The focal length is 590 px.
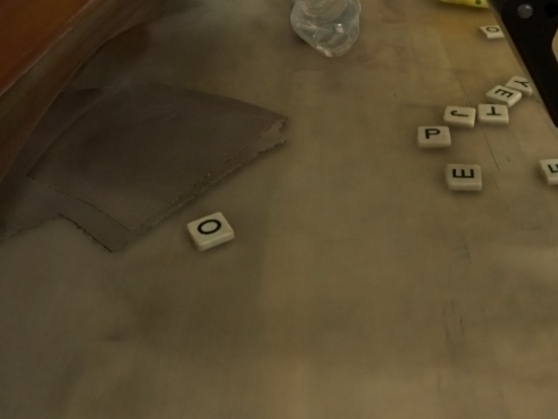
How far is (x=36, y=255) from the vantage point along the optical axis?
292 millimetres

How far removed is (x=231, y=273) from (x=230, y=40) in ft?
0.943

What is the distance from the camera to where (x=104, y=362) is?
233 millimetres

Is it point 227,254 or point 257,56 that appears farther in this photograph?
point 257,56

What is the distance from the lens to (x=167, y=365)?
229 millimetres

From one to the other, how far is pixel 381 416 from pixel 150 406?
8.5 centimetres

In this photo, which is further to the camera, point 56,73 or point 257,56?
point 257,56

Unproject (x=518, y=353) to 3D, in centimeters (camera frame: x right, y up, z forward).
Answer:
(8.9, -5.7, 20.9)

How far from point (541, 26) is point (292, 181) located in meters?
0.169

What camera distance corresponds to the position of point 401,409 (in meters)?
0.200

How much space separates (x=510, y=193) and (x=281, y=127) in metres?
0.149

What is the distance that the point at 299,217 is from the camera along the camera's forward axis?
0.294 m

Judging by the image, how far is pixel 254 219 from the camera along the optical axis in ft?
0.975

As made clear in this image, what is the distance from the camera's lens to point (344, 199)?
0.988ft

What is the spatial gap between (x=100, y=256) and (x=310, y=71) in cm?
22.1

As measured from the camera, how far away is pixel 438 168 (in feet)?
1.027

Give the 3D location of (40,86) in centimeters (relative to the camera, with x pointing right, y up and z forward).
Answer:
(-11.6, 5.5, 26.8)

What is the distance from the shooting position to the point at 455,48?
0.441 meters

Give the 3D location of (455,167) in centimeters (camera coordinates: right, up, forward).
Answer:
(9.3, 2.2, 30.3)

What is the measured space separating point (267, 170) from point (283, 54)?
16.6 centimetres
